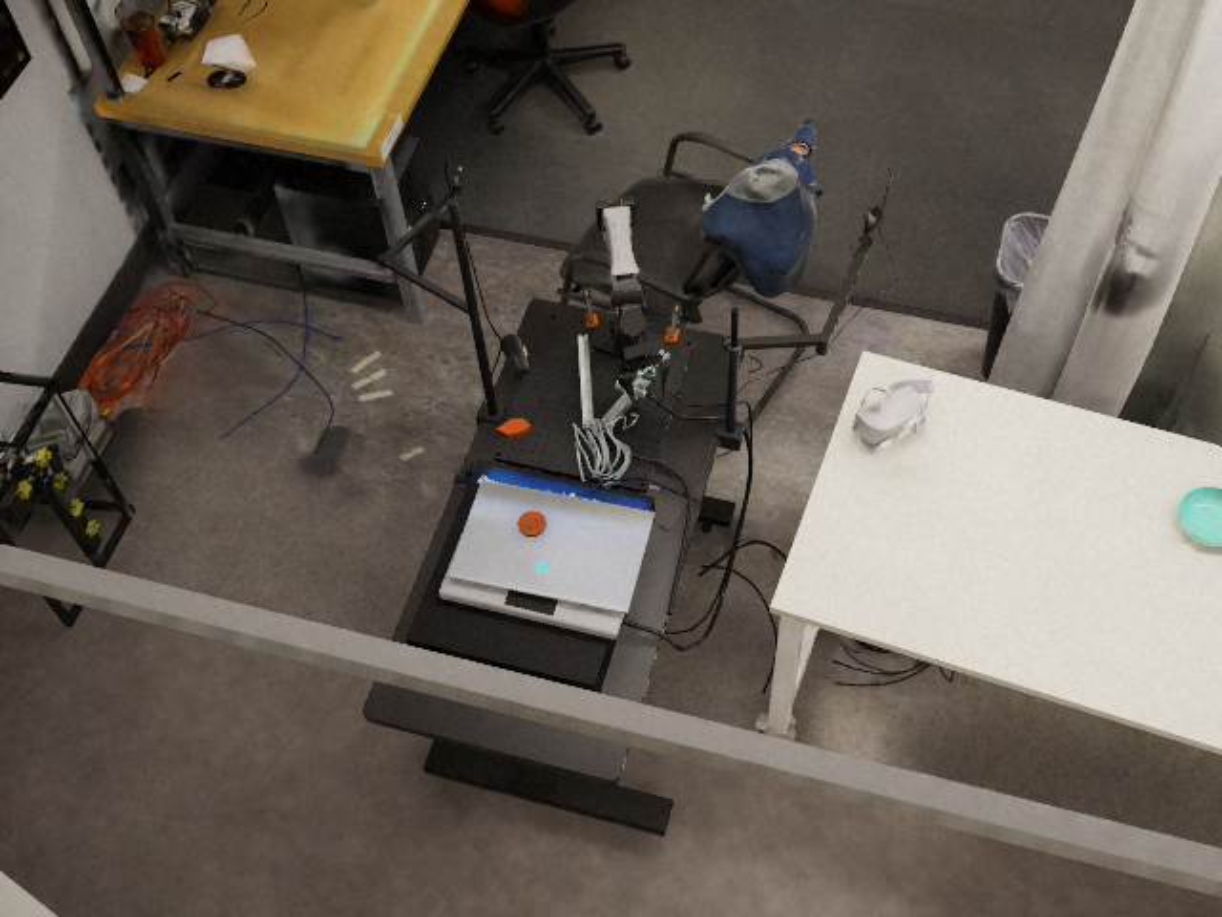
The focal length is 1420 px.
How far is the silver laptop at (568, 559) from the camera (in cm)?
314.0
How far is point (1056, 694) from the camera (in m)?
2.989
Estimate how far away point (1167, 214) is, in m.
3.066
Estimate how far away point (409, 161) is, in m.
4.366
